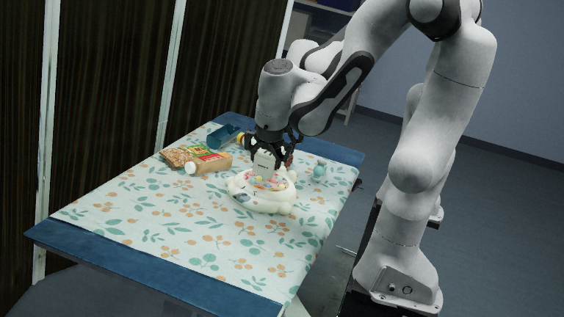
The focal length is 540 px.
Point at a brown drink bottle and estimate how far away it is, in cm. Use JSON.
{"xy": [222, 160], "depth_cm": 170.2}
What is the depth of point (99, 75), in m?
1.96
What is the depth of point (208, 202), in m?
1.51
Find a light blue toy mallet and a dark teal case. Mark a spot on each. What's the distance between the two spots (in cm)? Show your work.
Light blue toy mallet: at (316, 172), depth ≈ 177.8 cm
Dark teal case: at (225, 130), depth ≈ 200.0 cm
Gap across the image ≈ 35.8 cm
Depth gap = 200.0 − 177.8 = 22.2 cm
Straight-line distance = √(gap across the image² + depth gap²) = √(35.8² + 22.2²) = 42.1 cm
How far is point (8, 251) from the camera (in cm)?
182.5
